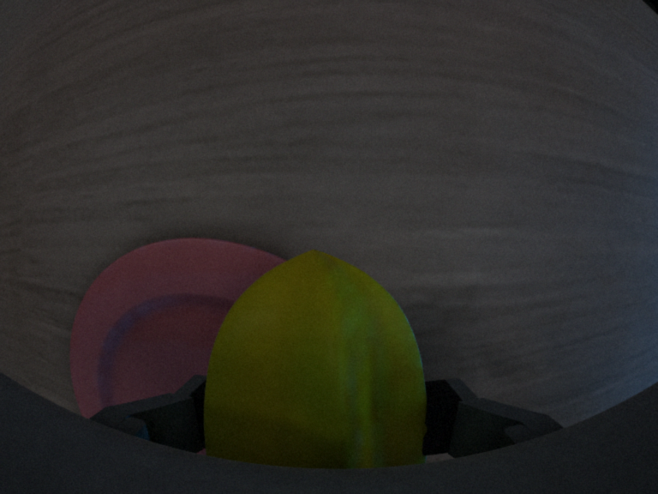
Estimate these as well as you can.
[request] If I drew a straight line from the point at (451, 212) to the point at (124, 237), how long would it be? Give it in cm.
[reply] 19.8cm.
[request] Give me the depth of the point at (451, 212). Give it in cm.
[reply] 15.4cm.
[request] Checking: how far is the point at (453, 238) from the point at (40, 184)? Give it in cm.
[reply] 31.2cm.
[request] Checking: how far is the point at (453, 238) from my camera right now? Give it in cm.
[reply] 15.4cm.
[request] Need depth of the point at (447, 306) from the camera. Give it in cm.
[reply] 15.5cm.
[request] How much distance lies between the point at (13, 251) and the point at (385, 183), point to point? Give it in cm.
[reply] 32.5cm.
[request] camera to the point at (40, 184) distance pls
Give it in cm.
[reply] 15.8cm.
